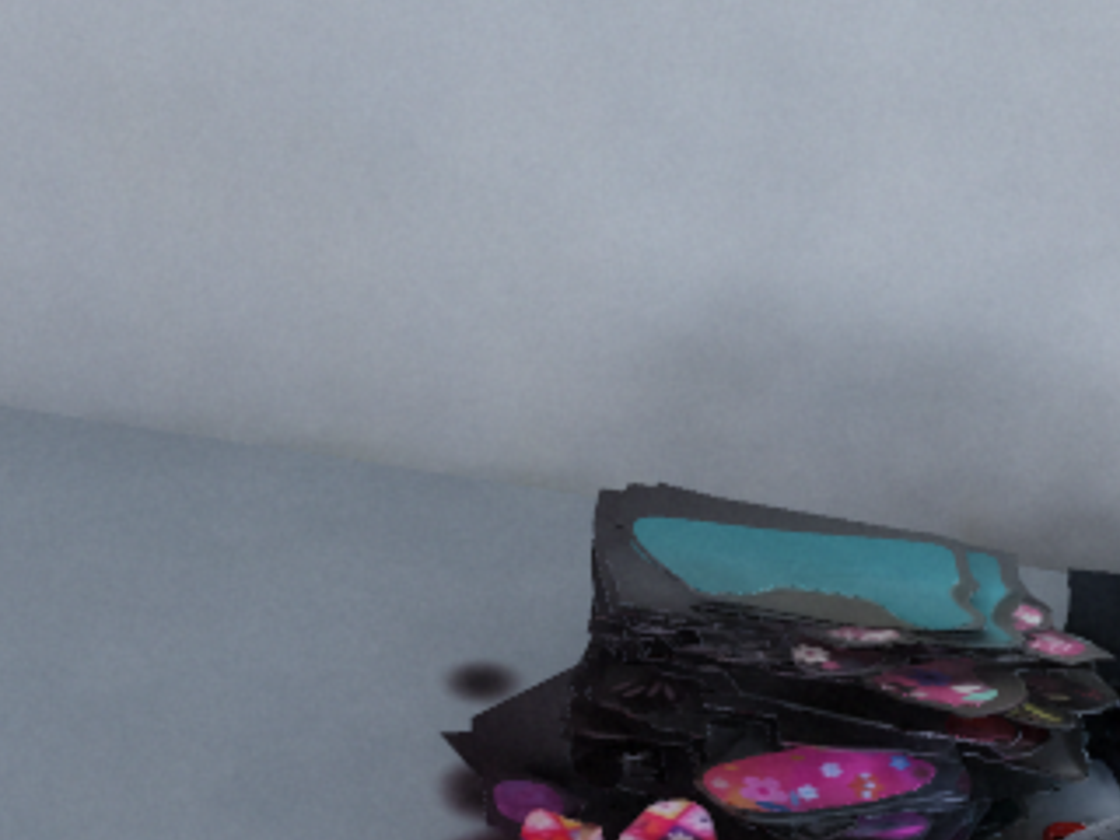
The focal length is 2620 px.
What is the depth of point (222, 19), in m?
2.31
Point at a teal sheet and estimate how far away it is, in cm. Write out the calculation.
Position in the image: (925, 593)
Opposite edges: (626, 534), (971, 594)
Apparent span = √((971 − 626)² + (594 − 534)²) = 350 px
True span ≈ 27.6 cm
Distance = focal length × true span / apparent span = 2620 × 27.6 / 350 = 206.6 cm
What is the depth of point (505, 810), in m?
1.88
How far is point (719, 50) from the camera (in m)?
2.26
